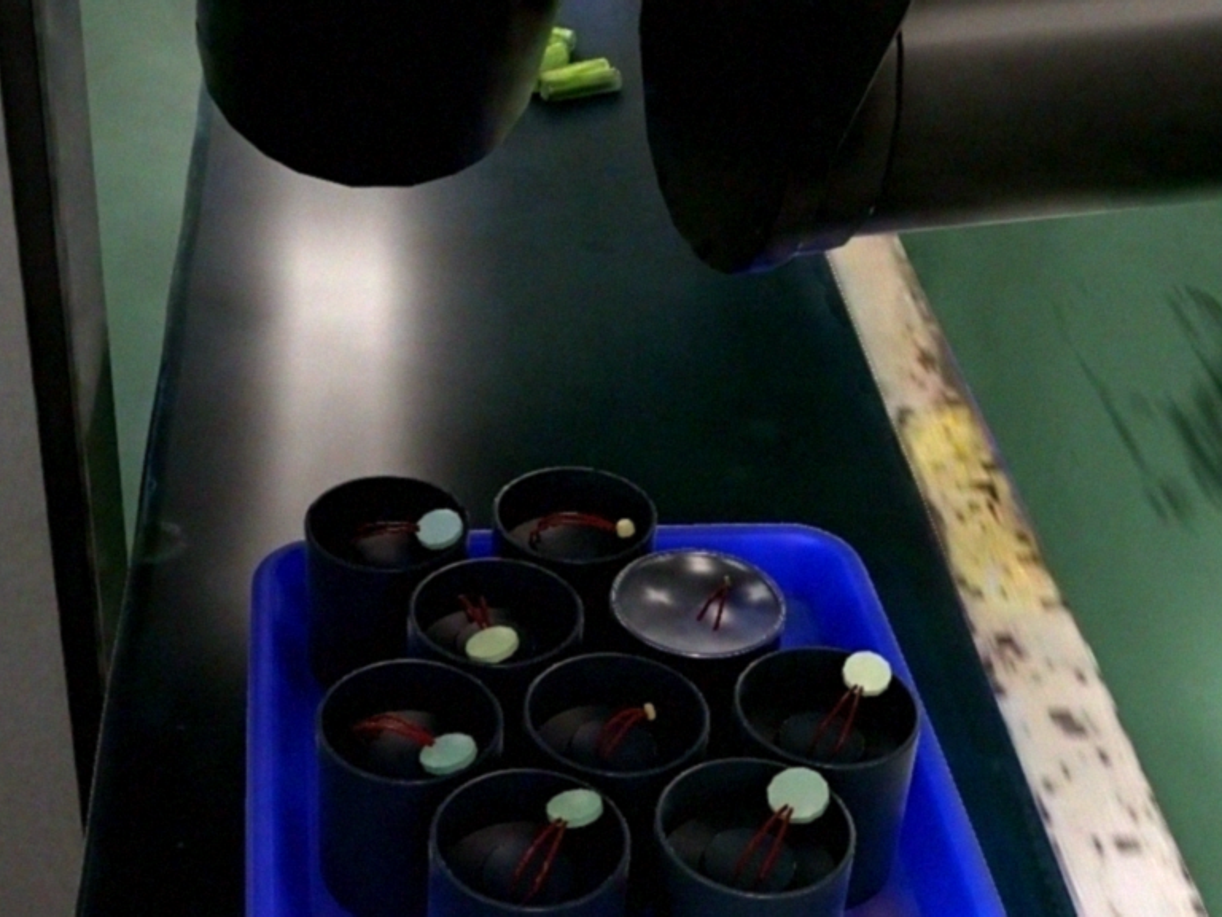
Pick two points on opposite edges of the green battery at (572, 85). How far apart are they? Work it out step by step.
Real span ≈ 5.2 cm
Edges: (541, 91), (621, 78)
Span in the image = √((621 − 541)² + (91 − 78)²) = 81 px
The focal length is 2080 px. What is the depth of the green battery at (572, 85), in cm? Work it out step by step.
Distance = focal length × real span ÷ span in the image = 2080 × 5.2 ÷ 81 = 133.5 cm
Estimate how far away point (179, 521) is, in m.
0.912
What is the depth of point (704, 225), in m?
0.435
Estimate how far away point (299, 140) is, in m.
0.435
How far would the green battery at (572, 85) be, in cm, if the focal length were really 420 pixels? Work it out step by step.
Distance = focal length × real span ÷ span in the image = 420 × 5.2 ÷ 81 = 27.0 cm
